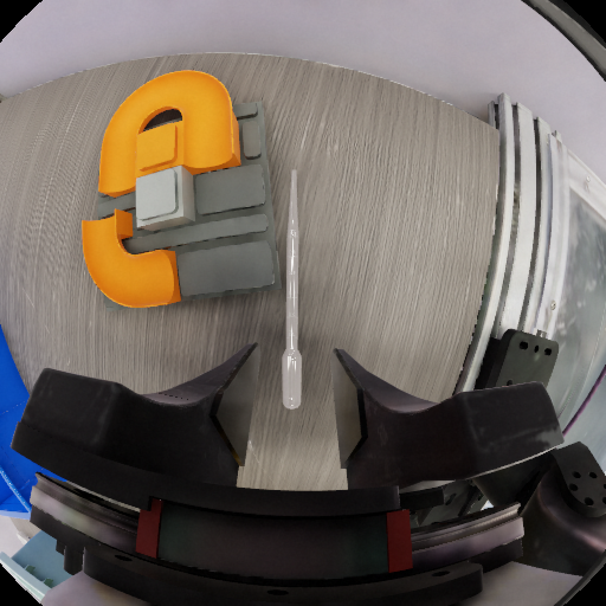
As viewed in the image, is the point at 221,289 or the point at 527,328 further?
the point at 527,328

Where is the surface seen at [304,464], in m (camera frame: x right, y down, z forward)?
(0.001, 0.125, 0.189)

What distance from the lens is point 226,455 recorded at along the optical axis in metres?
0.09

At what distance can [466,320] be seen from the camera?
0.582ft

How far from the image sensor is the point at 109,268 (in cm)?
15.2

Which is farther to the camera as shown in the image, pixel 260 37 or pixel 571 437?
pixel 571 437

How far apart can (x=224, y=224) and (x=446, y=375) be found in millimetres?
186

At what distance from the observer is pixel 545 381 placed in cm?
16.1

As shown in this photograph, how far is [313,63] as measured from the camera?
0.15 meters

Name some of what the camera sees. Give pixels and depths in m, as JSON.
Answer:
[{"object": "gray ridged block", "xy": [205, 240], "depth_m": 0.157}, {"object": "clear tube", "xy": [290, 381], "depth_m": 0.166}]

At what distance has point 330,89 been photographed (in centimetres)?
15.6

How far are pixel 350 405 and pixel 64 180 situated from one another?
27.5cm

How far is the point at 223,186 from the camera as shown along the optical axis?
0.15m

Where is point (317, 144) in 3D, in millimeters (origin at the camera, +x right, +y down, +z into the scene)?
(10, -105, 162)

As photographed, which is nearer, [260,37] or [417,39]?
[417,39]

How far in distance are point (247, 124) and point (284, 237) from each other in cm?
7.8

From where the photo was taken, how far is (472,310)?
0.579 feet

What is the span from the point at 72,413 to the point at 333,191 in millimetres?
172
